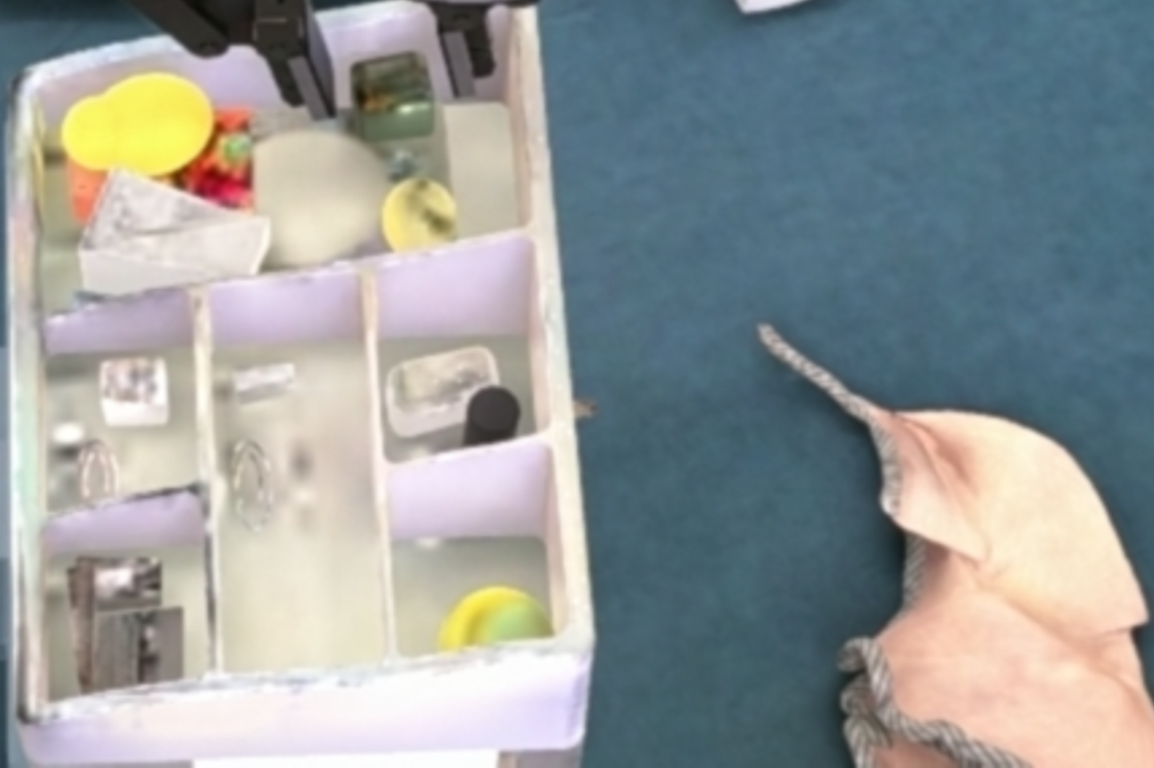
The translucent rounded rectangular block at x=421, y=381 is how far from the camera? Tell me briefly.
878 millimeters, roughly.

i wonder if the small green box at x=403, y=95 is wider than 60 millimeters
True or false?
False.

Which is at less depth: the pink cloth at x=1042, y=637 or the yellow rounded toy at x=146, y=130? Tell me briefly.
The nearer one is the yellow rounded toy.

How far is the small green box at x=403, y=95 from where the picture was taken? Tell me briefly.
Maybe 914 millimeters.

